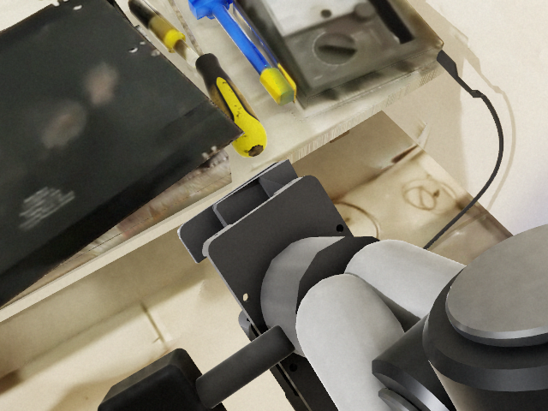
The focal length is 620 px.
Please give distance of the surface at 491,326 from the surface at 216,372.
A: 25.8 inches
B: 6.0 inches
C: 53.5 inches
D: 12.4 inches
B
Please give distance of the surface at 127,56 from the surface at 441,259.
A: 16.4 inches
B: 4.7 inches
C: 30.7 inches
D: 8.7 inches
A
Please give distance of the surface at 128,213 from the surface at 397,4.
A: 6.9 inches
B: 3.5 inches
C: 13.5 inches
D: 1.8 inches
C
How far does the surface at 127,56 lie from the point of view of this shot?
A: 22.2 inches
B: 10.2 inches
A
